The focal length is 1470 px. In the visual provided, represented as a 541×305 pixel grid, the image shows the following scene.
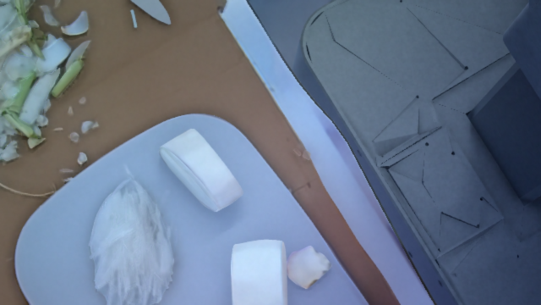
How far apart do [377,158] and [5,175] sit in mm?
602

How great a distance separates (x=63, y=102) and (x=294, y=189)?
0.193 meters

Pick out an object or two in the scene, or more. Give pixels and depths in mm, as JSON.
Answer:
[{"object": "knife", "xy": [151, 8], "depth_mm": 1166}, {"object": "thick white radish chunk", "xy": [215, 196], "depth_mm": 1089}]

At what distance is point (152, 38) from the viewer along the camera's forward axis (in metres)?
1.165

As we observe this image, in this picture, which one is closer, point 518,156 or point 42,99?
point 42,99

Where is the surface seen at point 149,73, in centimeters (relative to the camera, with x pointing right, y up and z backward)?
(-9.6, 6.2, -116.0)

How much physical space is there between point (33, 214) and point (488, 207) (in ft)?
2.184

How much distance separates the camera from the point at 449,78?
5.471ft

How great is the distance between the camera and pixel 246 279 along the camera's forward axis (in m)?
1.079

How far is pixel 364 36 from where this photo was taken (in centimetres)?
167.0

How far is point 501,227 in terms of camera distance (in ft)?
5.385

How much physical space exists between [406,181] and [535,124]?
0.741 feet

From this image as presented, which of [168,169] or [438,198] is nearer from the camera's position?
[168,169]

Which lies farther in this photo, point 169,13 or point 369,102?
point 369,102

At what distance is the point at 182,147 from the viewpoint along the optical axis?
1.094m

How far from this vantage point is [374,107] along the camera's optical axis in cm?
165.7

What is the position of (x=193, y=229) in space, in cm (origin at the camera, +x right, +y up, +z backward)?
(-6.0, -5.9, -113.4)

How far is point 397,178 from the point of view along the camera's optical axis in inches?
64.70
